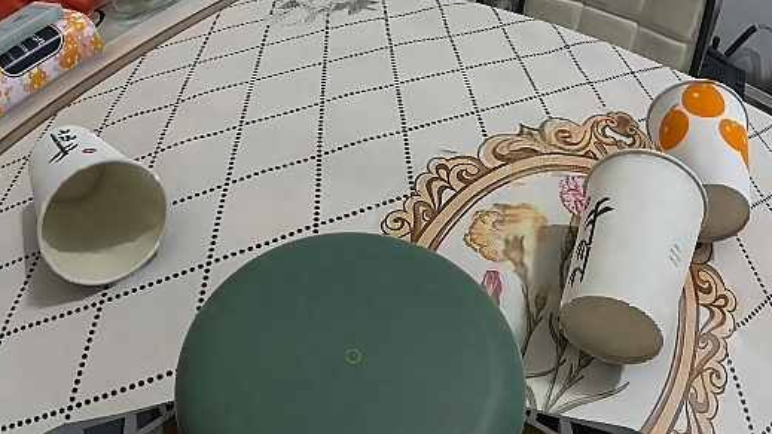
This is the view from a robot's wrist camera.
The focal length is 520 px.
Along the line the hand is pointing, how far ahead of the fingertips does the tissue pack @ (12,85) lie? I need it in cm. Leave out the unit.
29.4
Ignoring left-right and up-down, how far ahead of the fingers along the approach axis is the white paper cup @ (638,201)? I need it in cm. Leave out the unit.
11.1
Find the gripper-frame vertical offset from the pointing axis to the white paper cup @ (638,201). I need it in cm. Leave out the unit. Use signs: + is up.
4.1
Which way in the onboard image, up or down, gets the tool pointing at the tissue pack?
up
Quick one: lateral offset from the jaws to the white paper cup @ (638,201)? I need it in cm. Leave out the unit. Count left as positive.
-13.7
State the lateral offset of the tissue pack with respect to the gripper tips. I need it in cm. Leave out the unit. Count left as positive.
29.7
